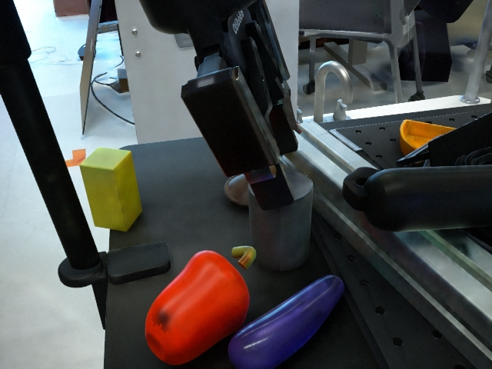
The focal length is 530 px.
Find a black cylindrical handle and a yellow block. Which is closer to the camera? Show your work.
Black cylindrical handle: pixel (427, 211), depth ≈ 30.8 cm
Yellow block: pixel (118, 169), depth ≈ 40.4 cm
Depths: 30.8 < 40.4
Closer: black cylindrical handle
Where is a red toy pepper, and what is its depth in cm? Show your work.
Pixel: (174, 317)
Opposite edges: (158, 357), (236, 269)
Size in the image = sqrt((236 - 158)^2 + (357 - 269)^2) = 118 px
True size ≈ 6.7 cm
Distance from the camera = focal length * true size / size in the image = 530 * 6.7 / 118 = 30.1 cm
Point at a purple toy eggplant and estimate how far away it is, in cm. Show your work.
Pixel: (274, 331)
Opposite edges: (276, 306), (302, 345)
Size in the image = sqrt((302 - 276)^2 + (345 - 306)^2) = 47 px
True size ≈ 2.7 cm
Distance from the camera = focal length * true size / size in the image = 530 * 2.7 / 47 = 30.4 cm
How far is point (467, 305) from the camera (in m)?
0.289
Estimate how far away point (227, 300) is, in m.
0.310
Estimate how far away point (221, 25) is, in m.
0.284
